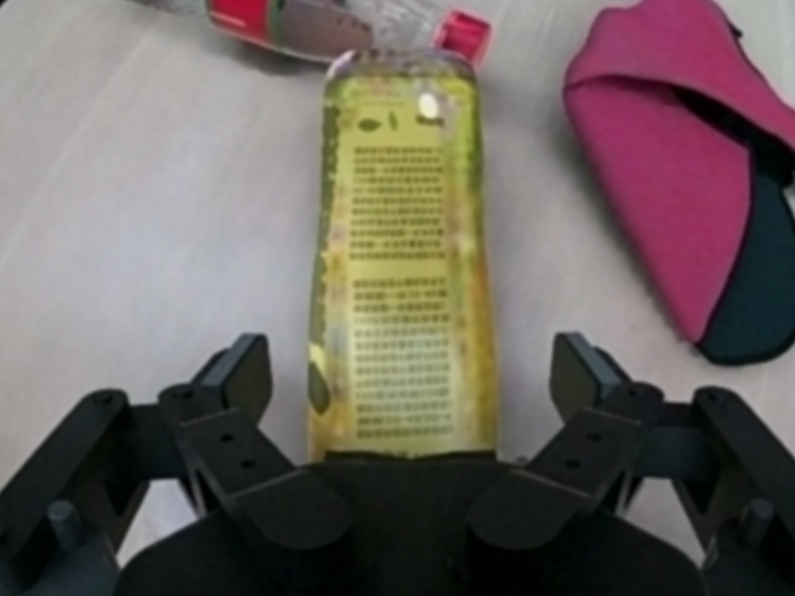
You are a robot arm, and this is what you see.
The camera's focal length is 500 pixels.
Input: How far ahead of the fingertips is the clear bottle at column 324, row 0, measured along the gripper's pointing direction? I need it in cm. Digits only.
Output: 6.3
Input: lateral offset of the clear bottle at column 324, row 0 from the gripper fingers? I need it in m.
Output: 0.036 left
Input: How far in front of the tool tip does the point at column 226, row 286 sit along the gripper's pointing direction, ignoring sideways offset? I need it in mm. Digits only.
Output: 54
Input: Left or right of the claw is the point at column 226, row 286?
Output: left
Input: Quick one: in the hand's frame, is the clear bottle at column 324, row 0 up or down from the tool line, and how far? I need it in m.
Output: 0.125 up
